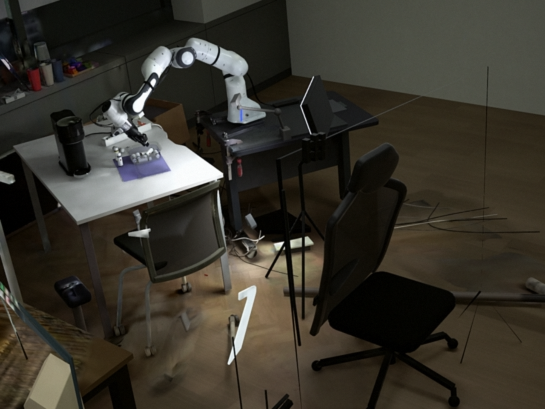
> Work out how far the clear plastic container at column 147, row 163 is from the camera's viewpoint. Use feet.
The camera is 14.7ft from the clear plastic container at column 147, row 163.
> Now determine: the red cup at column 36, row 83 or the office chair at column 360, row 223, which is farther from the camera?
The red cup is the farther one.
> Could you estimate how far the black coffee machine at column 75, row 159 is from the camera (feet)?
Depth: 14.7ft.
